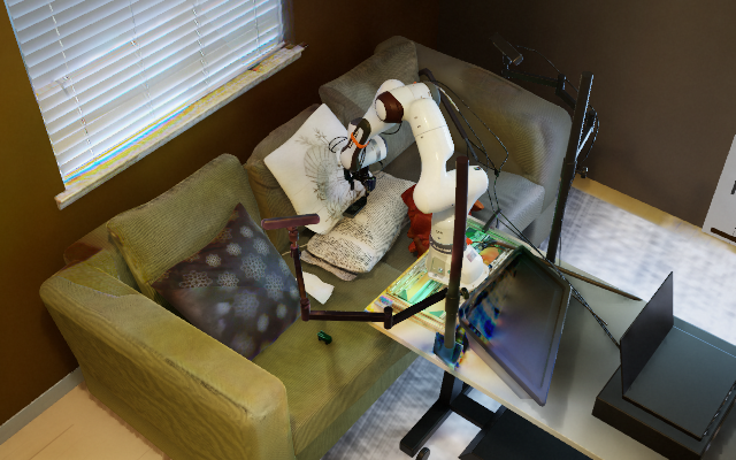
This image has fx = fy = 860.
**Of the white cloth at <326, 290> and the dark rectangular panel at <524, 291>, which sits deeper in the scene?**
white cloth

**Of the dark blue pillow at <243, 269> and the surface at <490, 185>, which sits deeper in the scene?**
surface at <490, 185>

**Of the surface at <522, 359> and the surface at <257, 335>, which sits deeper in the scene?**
surface at <257, 335>

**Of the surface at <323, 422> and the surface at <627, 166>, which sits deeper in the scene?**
surface at <627, 166>

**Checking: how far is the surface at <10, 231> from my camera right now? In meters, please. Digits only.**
3.00

